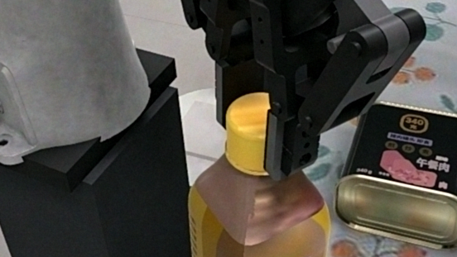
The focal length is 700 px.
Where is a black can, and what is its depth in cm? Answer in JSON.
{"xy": [431, 191], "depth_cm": 46.7}
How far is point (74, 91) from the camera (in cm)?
56.8
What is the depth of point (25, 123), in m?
0.568
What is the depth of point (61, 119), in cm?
57.5
